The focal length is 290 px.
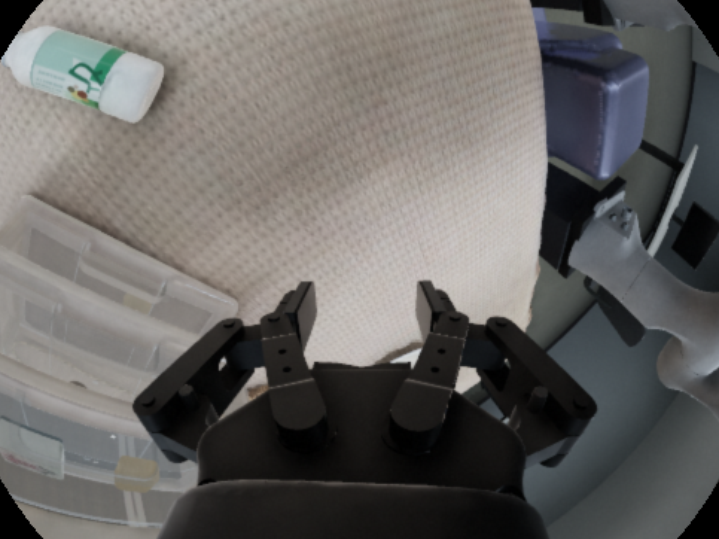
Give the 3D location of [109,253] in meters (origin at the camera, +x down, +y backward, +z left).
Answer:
(-0.011, -0.153, 0.182)

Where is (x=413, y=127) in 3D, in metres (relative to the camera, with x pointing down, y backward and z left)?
(-0.112, -0.205, -0.042)

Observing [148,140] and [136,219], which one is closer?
[148,140]

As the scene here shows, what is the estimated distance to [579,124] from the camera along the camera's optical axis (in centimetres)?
32.1

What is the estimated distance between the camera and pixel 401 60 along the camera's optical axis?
0.545 ft

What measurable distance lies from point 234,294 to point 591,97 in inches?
20.60

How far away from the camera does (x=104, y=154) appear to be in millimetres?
122

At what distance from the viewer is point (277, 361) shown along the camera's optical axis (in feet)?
0.257

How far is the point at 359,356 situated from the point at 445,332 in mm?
298

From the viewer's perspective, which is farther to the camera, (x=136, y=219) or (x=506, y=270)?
(x=506, y=270)

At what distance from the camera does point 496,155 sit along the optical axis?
0.837 feet

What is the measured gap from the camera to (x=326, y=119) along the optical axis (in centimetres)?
17.7

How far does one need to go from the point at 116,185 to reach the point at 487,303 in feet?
1.645

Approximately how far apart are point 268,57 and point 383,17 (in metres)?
0.083

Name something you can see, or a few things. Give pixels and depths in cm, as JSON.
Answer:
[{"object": "white bottle", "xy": [116, 94], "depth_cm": 8.5}]

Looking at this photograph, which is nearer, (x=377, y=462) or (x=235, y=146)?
(x=377, y=462)

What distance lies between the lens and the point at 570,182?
475 mm

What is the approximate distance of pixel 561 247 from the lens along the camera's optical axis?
47.2cm
